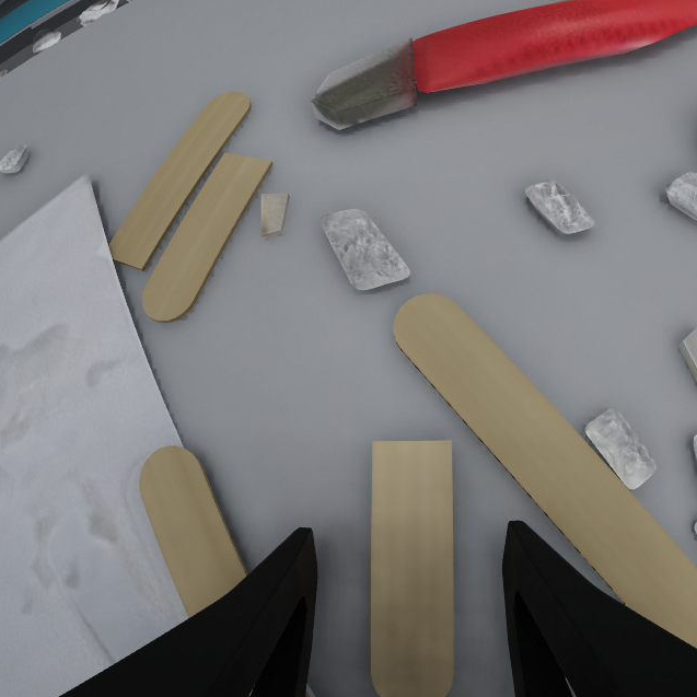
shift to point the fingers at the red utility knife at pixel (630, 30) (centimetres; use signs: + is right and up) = +8.1, +12.5
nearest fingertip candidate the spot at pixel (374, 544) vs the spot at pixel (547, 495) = spot at pixel (374, 544)
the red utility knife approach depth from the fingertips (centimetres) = 11.6
